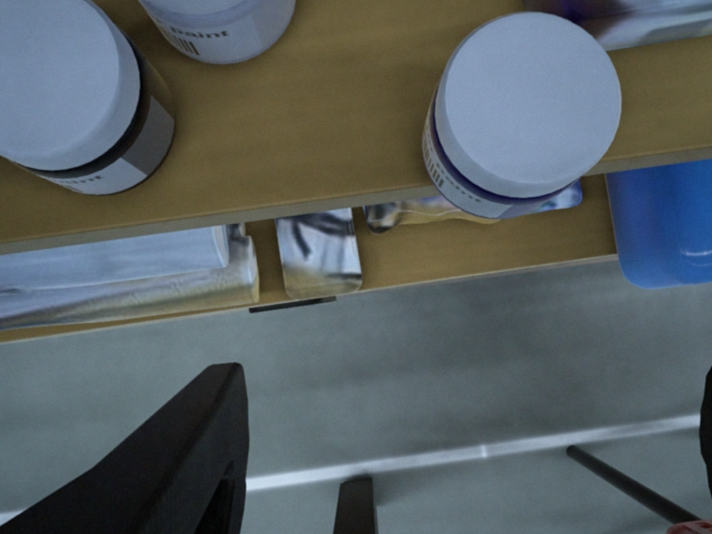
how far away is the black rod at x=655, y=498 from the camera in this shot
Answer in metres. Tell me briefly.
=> The black rod at x=655, y=498 lies at roughly 0.696 meters from the camera.
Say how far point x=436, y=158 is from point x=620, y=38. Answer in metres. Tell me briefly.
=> Between point x=436, y=158 and point x=620, y=38, the distance is 0.075 meters.
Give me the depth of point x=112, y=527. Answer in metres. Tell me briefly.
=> Point x=112, y=527 sits 0.061 meters from the camera.
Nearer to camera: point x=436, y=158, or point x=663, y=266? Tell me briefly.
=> Of point x=436, y=158 and point x=663, y=266, the one in front from the camera's view is point x=436, y=158.
